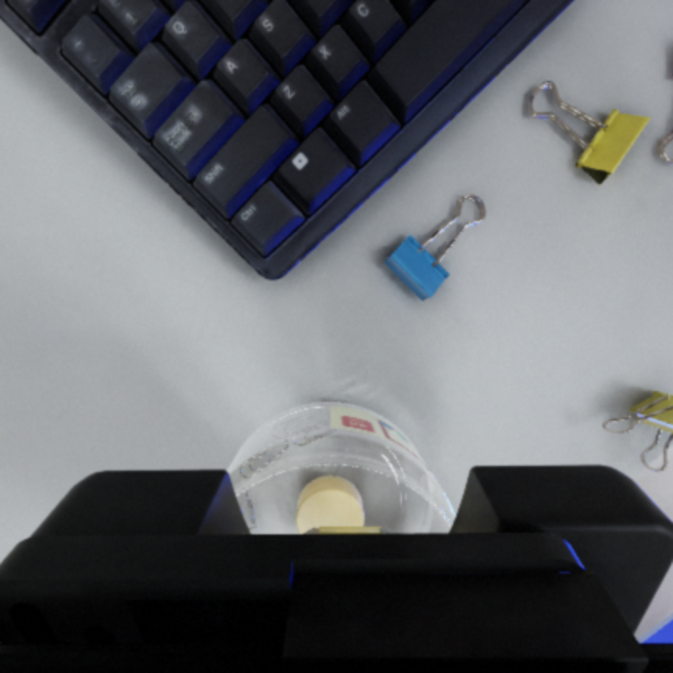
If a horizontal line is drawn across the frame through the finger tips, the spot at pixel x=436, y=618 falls below it.
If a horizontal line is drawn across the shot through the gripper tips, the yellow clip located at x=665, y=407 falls above it.
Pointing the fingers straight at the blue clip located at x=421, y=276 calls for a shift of 32 mm to the right and 86 mm up.
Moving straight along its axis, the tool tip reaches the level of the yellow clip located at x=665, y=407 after 49 mm.
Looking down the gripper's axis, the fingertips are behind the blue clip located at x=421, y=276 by 66 mm.
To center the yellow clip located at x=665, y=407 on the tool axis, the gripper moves 148 mm to the right and 30 mm up.
